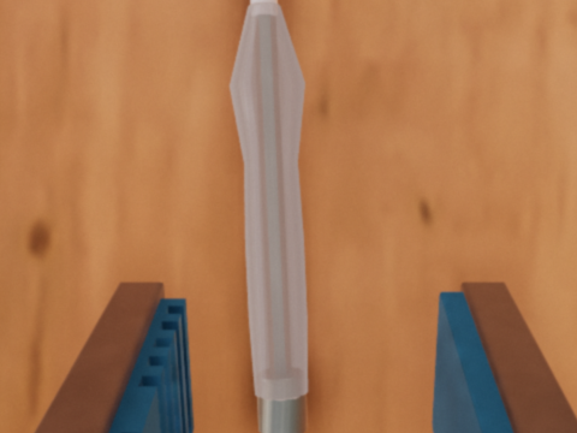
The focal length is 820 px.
[INFO] the small clear handled screwdriver at x=277, y=247 range from camera (cm): 14.2
[INFO] depth to pixel x=160, y=381 (cm): 9.1
[INFO] which farther pixel x=277, y=413 vs pixel x=77, y=420: pixel x=277, y=413
[INFO] pixel x=114, y=331 z distance from camera (cm): 9.7
[INFO] range pixel x=506, y=391 to the small clear handled screwdriver at x=277, y=247 (cm): 6.5
[INFO] pixel x=140, y=344 / pixel x=114, y=331 distance (cm): 0.4
[INFO] pixel x=506, y=391 camera distance (cm): 8.4
[INFO] pixel x=140, y=344 camera distance (cm): 9.5
